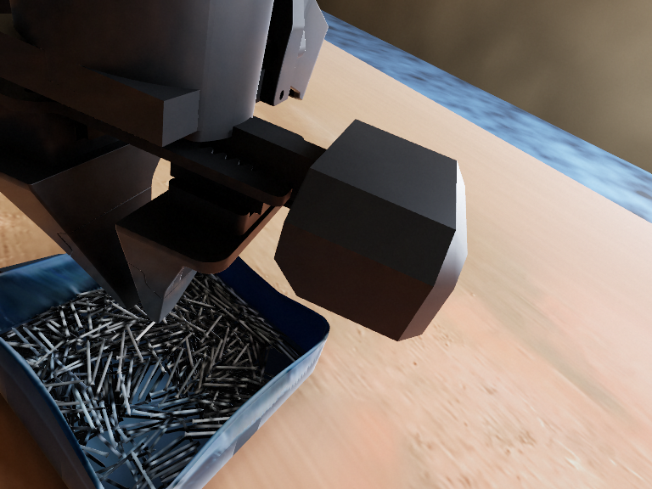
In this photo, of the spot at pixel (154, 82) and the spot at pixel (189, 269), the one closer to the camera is the spot at pixel (154, 82).
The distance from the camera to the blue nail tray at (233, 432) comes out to 13.2 cm.
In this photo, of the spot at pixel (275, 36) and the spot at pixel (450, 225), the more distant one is the spot at pixel (275, 36).
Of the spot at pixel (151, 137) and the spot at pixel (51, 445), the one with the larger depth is the spot at pixel (51, 445).
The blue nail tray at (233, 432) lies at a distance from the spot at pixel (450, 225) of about 10.7 cm.
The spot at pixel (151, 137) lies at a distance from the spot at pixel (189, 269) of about 6.6 cm.
